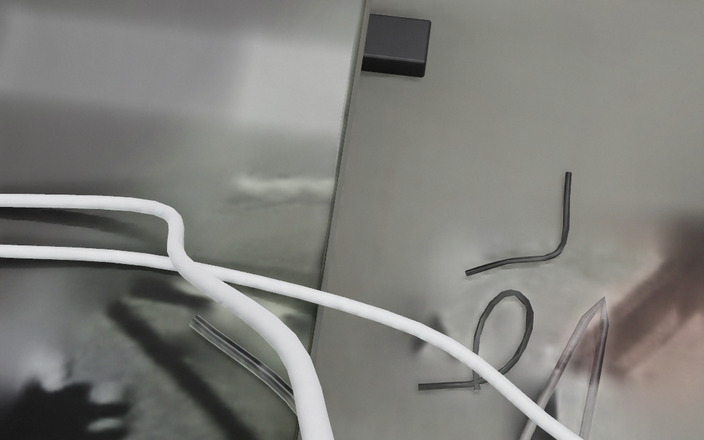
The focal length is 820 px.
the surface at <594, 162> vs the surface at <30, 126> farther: the surface at <594, 162>
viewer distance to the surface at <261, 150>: 26.2 cm
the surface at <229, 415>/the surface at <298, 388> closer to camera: the surface at <298, 388>
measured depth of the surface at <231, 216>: 25.6 cm
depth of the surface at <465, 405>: 102.4 cm
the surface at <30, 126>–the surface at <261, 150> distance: 7.6 cm
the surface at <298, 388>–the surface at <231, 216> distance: 14.9 cm
